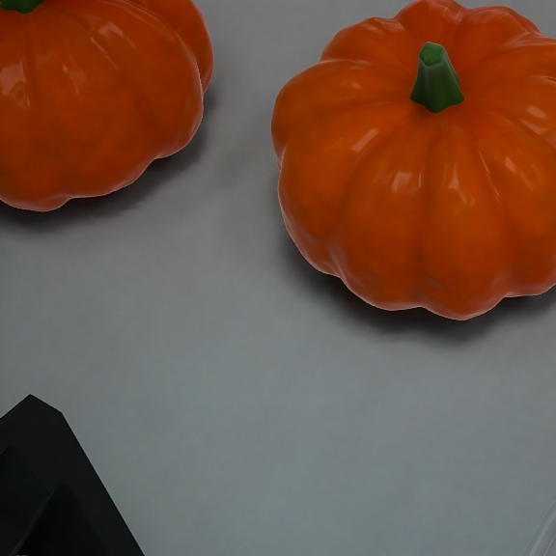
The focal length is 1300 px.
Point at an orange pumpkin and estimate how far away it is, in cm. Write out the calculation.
Pixel: (504, 137)
Opposite edges: (394, 16), (494, 306)
Apparent size = √((494 - 394)² + (306 - 16)²) = 307 px
True size ≈ 8.0 cm
Distance from the camera = focal length · true size / apparent size = 1300 · 8.0 / 307 = 33.9 cm
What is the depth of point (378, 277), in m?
0.32
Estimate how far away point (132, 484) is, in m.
0.33
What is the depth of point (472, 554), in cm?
30.6
